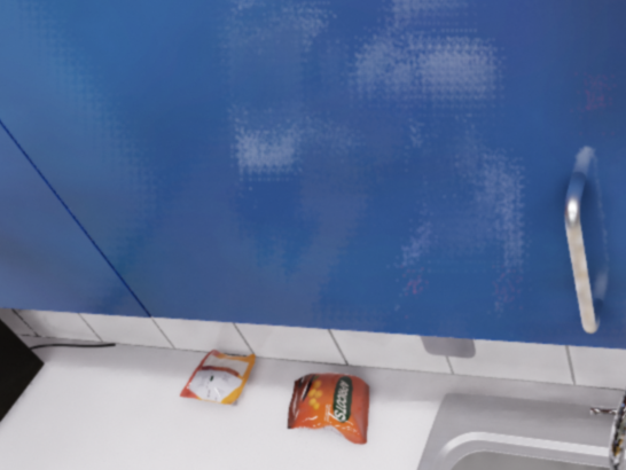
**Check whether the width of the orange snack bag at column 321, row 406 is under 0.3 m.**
yes

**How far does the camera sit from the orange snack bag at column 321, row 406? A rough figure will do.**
1.2 m

